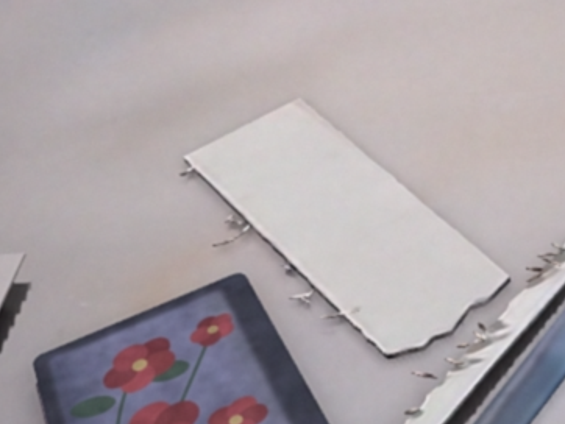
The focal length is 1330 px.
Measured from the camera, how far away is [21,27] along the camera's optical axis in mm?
1381

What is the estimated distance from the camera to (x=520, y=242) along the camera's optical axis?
37.10 inches

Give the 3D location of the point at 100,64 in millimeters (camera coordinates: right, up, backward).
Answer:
(-175, 142, -1280)

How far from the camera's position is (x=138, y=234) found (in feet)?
3.477

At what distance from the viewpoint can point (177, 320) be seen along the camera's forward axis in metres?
0.946

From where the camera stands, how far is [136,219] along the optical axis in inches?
42.36

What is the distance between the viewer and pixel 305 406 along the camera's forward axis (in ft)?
2.799

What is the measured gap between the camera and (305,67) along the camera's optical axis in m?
1.187

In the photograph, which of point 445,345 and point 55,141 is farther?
point 55,141

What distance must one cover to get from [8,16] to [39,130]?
24.2 cm

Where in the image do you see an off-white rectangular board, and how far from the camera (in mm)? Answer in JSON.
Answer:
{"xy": [323, 173], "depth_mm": 1051}

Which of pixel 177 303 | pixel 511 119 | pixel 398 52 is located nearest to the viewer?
pixel 177 303

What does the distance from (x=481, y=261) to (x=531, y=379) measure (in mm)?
115

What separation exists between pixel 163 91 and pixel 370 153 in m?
0.242

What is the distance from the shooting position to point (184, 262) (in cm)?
101.8

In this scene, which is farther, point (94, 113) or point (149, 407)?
point (94, 113)

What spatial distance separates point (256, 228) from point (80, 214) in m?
0.167

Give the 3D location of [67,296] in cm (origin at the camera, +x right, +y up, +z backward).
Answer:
(-16.3, -6.4, -102.2)
